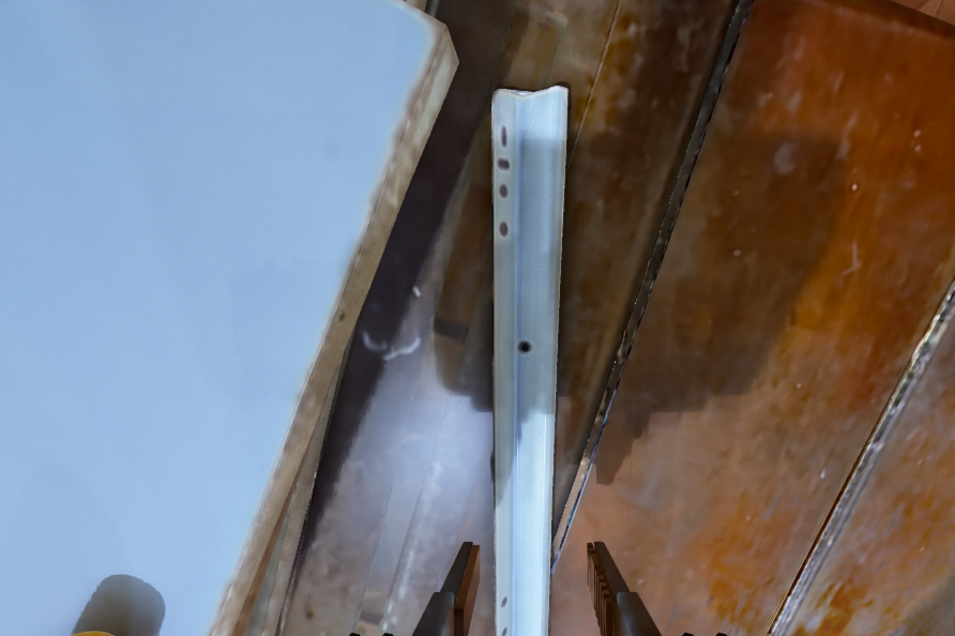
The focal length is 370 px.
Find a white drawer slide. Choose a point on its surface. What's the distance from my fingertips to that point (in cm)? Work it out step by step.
Where the fingertips would meet: pixel (533, 561), depth ≈ 15.0 cm
White drawer slide: pixel (529, 422), depth ≈ 17.1 cm
Forward = object depth − fingertip depth = 17.1 − 15.0 = 2.1 cm
Right of the fingertips ≈ -0.2 cm
Down from the fingertips ≈ -5.2 cm
Distance = √(forward² + right² + down²) = √(2.1² + (-0.2)² + (-5.2)²) = 5.6 cm
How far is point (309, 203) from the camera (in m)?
0.082
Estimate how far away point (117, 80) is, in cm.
7.7
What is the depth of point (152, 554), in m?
0.100
